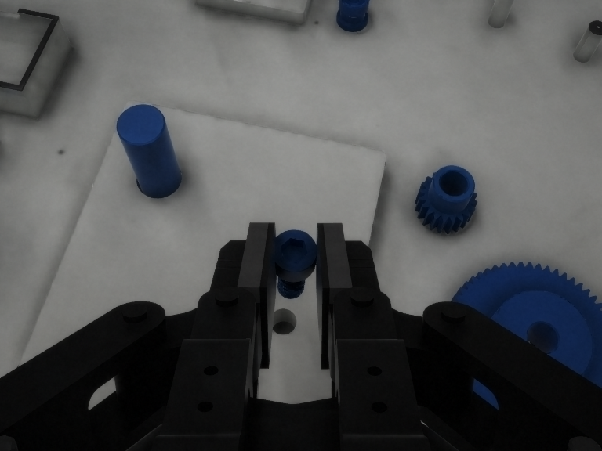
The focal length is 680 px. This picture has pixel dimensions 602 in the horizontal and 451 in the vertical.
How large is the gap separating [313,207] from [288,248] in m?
0.06

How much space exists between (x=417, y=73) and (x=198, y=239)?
0.12 m

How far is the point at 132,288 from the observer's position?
23.8cm

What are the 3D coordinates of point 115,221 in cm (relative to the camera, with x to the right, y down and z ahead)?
(-6.8, -0.1, 24.9)

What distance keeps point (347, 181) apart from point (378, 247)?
28 millimetres

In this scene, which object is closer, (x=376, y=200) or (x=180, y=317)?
(x=180, y=317)

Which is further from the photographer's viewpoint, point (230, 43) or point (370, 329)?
point (230, 43)

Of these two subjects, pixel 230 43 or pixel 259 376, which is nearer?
pixel 259 376

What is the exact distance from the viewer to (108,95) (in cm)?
29.0

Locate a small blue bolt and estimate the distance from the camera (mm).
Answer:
(303, 255), 190 mm

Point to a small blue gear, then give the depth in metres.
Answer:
(449, 200), 0.247 metres

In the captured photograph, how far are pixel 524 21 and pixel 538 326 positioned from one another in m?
0.15

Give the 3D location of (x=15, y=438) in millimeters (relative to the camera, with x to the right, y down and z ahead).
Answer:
(-46, 35, 111)

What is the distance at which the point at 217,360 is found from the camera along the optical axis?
117 mm

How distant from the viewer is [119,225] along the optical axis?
0.816 feet

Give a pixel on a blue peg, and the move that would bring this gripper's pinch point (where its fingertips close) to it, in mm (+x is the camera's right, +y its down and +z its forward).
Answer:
(156, 167), offset (-48, -31, 54)

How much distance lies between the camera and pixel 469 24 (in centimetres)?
30.9

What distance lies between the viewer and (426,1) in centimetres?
31.5

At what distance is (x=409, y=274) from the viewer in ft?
0.84

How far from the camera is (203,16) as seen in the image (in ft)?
1.01
